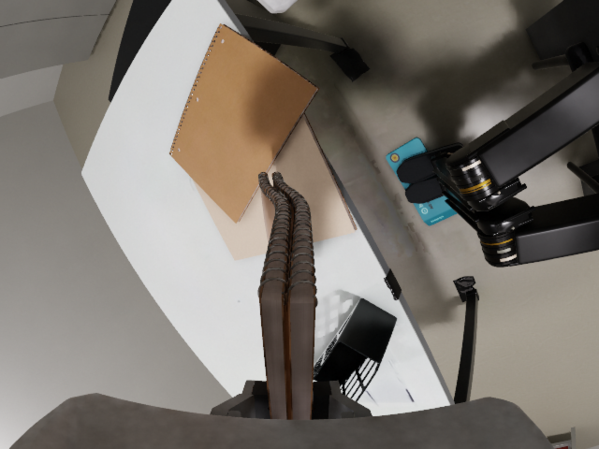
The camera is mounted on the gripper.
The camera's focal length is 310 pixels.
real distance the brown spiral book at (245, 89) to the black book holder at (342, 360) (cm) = 52.8
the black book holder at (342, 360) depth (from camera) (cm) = 58.2
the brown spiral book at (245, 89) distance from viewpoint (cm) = 40.8
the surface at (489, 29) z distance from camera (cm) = 72.7
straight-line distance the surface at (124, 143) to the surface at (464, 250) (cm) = 120.4
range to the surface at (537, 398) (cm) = 116.5
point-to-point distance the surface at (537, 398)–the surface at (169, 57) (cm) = 213.9
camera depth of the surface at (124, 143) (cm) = 63.3
